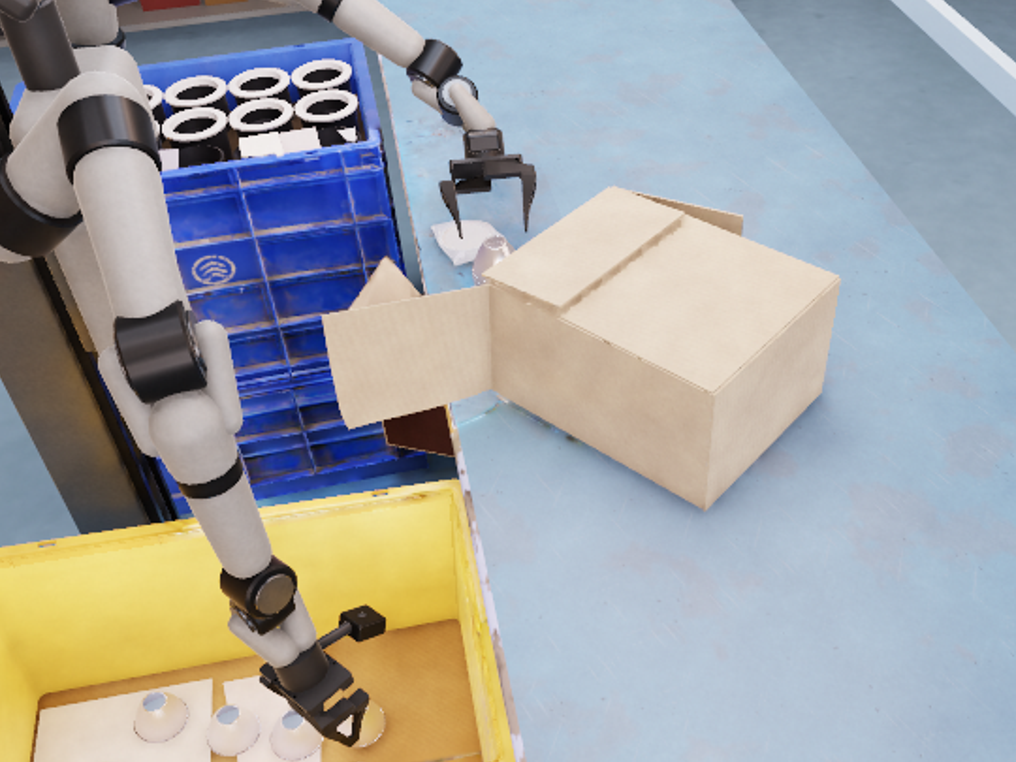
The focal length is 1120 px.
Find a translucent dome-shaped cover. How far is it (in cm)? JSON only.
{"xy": [151, 717], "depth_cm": 147.1}
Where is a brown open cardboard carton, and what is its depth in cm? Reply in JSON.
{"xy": [574, 343], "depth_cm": 124.4}
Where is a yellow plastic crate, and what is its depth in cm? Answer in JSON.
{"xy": [91, 629], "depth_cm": 146.7}
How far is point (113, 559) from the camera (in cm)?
138.8
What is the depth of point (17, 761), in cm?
142.4
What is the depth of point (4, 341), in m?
1.392
